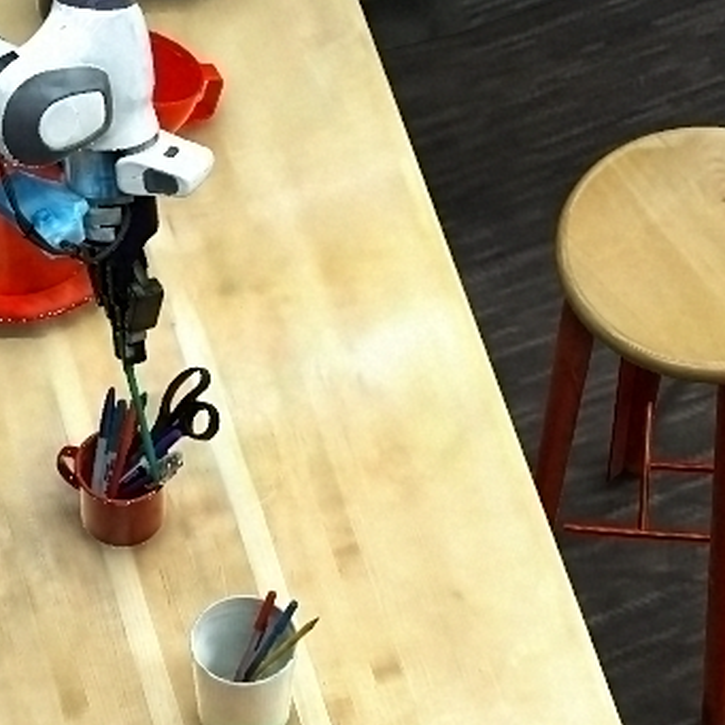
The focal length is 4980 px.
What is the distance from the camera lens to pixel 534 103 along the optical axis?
6.331m

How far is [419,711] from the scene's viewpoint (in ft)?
15.096

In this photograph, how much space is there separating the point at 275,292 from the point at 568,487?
115.3 centimetres

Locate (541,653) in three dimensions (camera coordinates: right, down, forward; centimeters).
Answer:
(16.7, 27.2, 464.2)

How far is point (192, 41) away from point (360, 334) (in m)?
0.411

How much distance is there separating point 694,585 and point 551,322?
16.61 inches

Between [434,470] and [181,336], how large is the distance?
29.2 cm

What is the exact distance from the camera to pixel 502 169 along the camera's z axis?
20.565ft

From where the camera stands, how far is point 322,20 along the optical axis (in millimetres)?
5105

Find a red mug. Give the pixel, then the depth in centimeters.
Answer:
[124,513], 465.7 centimeters

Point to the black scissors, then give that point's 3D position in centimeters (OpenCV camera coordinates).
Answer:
[181,415], at (-16.8, 5.0, 464.4)

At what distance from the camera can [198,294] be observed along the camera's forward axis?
4889 mm

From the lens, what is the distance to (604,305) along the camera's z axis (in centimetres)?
528.5

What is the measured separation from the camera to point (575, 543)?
19.439 ft

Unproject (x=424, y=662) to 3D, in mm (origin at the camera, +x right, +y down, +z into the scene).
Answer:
(57, 279, 4634)

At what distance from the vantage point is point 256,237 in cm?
493.3
